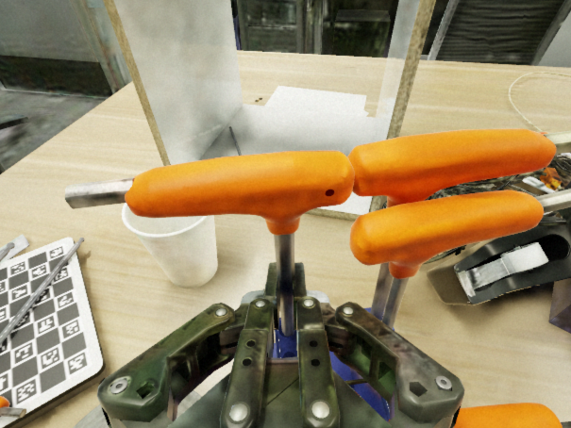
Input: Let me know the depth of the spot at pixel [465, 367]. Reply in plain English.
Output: It's roughly 0.290 m from the lens.
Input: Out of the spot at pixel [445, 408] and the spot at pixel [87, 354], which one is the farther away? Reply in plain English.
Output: The spot at pixel [87, 354] lies farther out.
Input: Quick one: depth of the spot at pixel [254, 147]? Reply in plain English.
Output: I'd say 0.546 m.
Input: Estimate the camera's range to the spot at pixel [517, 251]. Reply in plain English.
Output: Roughly 0.306 m.
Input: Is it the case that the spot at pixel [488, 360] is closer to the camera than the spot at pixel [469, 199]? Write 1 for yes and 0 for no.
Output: 0
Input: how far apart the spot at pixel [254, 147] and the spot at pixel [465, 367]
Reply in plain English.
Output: It comes to 0.437 m.
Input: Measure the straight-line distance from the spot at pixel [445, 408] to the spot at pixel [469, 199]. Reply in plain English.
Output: Just about 0.084 m.
